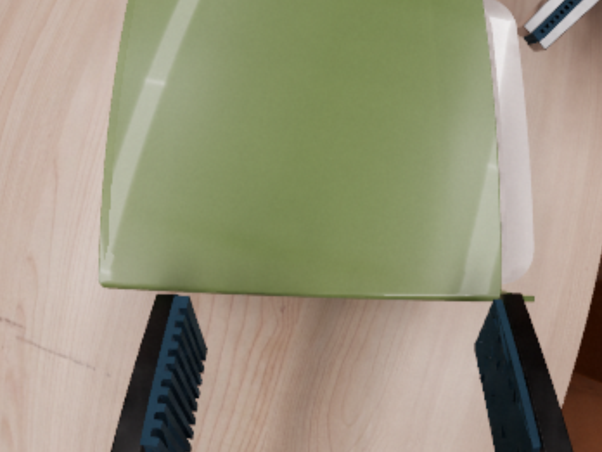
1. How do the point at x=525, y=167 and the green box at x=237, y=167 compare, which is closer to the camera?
the green box at x=237, y=167
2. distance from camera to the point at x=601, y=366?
49.9 centimetres
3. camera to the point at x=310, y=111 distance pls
14.4 centimetres
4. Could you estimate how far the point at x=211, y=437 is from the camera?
26.0 centimetres
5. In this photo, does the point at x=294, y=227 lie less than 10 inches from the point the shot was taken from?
yes
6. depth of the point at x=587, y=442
56.8 centimetres
